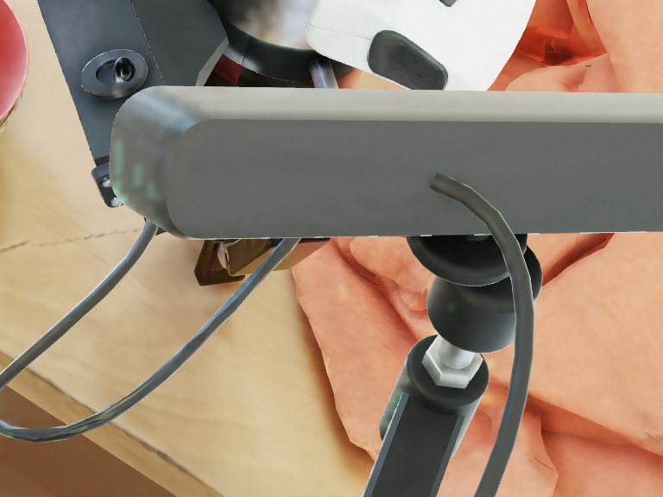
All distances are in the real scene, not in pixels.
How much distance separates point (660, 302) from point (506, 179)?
0.47 m

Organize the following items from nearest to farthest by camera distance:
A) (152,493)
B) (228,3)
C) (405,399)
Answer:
(405,399)
(228,3)
(152,493)

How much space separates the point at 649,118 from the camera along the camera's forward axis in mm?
602

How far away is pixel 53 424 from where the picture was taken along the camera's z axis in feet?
4.26

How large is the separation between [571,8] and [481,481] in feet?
2.11

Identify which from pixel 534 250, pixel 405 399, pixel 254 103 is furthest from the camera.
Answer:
pixel 534 250

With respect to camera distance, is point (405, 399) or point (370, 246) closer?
point (405, 399)

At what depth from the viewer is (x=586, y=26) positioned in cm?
115.7

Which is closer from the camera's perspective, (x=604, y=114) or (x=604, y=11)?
(x=604, y=114)

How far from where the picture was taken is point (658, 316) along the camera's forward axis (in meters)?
1.04

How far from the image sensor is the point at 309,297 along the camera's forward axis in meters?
1.10

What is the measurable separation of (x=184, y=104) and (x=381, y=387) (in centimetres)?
52.6

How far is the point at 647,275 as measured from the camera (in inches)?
40.98

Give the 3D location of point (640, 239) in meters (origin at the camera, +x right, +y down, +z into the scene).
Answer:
(0.129, -0.004, 1.040)

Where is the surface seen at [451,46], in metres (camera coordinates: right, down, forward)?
(0.044, -0.074, 0.914)

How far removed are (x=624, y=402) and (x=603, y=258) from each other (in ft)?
0.21

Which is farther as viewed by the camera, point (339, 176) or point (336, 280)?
point (336, 280)

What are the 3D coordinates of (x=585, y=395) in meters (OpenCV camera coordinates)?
(0.108, 0.062, 1.059)

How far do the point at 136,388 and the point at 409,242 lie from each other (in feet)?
0.91

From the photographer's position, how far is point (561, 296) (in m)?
1.04

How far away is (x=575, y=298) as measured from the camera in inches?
40.95

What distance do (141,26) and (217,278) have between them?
0.19m

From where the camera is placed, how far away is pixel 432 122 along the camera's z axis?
22.50 inches
